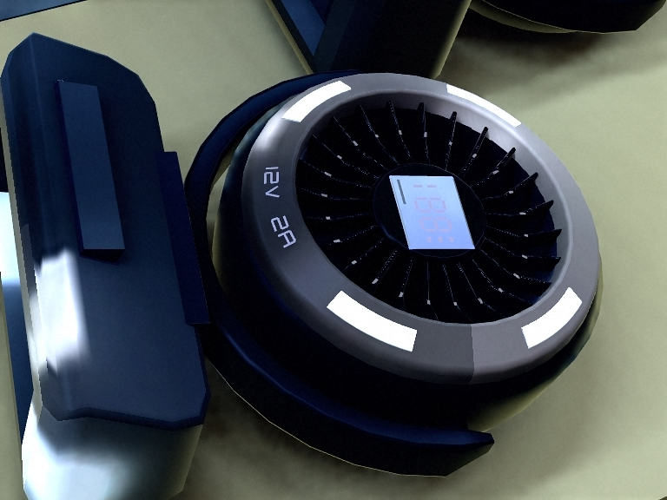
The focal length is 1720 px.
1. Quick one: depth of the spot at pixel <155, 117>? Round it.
Close to 80 cm.
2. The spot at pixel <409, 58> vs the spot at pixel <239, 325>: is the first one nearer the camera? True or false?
False
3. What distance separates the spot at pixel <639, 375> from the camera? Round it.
I'd estimate 88 cm.
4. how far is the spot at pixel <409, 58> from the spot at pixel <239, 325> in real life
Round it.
It's about 21 cm.
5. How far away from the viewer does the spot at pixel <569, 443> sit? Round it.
The spot at pixel <569, 443> sits about 85 cm away.
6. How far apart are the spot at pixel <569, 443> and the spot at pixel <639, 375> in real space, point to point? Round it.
The distance is about 6 cm.
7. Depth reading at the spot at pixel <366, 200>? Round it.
The spot at pixel <366, 200> sits about 78 cm away.
